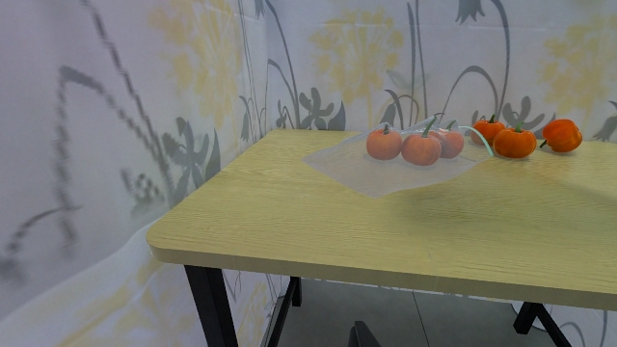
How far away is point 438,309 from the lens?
105.7cm

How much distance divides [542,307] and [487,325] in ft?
0.71

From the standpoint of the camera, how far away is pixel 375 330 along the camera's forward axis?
0.99m

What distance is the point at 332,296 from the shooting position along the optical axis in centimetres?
115.0

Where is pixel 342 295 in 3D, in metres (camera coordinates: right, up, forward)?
(0.155, -0.544, 1.152)

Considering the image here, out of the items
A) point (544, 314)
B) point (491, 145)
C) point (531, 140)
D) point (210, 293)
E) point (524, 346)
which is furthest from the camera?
point (524, 346)

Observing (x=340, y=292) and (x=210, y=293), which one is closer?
(x=210, y=293)

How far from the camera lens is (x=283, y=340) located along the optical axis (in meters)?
0.98

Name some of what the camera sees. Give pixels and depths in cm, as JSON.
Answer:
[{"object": "orange pumpkin", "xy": [513, 144], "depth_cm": 57.4}]

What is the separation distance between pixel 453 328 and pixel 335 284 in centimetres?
50.6

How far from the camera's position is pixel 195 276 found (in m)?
0.41

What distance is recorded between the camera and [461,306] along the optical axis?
106.4 centimetres

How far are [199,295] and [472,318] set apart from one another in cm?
109.8

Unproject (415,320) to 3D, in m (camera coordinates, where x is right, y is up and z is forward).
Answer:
(0.434, -0.594, 1.019)

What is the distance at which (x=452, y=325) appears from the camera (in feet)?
3.25

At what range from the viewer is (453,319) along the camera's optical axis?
3.323 feet

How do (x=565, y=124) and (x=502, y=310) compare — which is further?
(x=502, y=310)

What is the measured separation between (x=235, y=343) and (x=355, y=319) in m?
0.68
